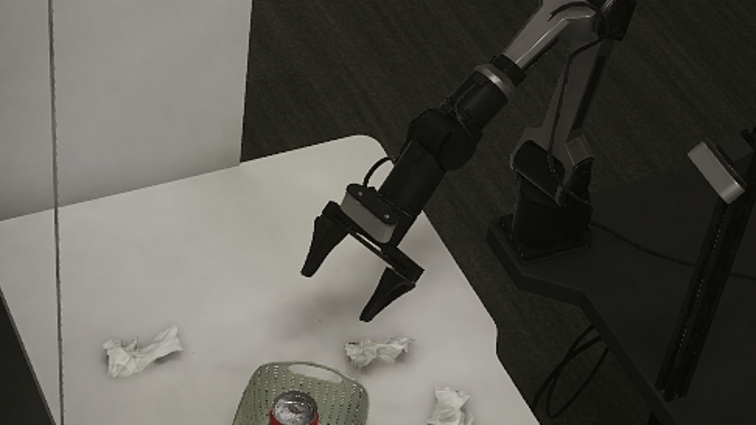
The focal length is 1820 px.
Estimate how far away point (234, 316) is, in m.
2.379
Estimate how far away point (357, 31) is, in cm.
398.2
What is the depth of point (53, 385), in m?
2.278
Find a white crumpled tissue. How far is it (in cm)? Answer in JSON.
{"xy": [162, 343], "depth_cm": 231.5}
